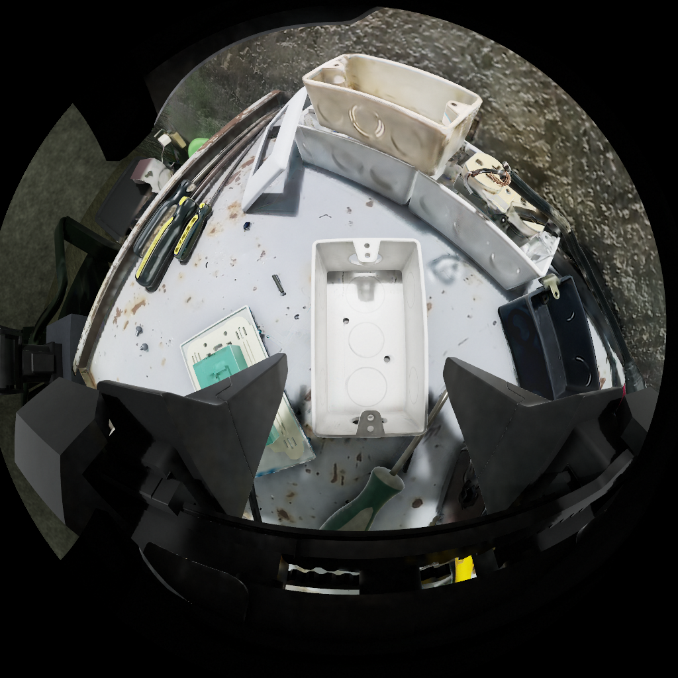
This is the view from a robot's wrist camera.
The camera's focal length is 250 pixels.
the green screwdriver located at [363, 512] camera depth (centimetres): 13.6
3D dist the black cord located at [549, 212] to the cream wall box located at [371, 103] (centimetres): 12.5
depth margin the spot at pixel [149, 239] over the cream wall box located at [371, 103] (centimetres): 8.0
the green screwdriver located at [363, 512] / the white wall box located at [355, 354] distance (centimetres): 11.0
depth reading for the large black yellow screwdriver located at [163, 242] (centimetres): 16.6
the spot at pixel [294, 494] depth from viewpoint (centimetres): 16.4
camera range to the black cord located at [549, 212] (centimetres): 9.9
range the spot at pixel [145, 207] to the large black yellow screwdriver located at [163, 242] (centimetres): 94.5
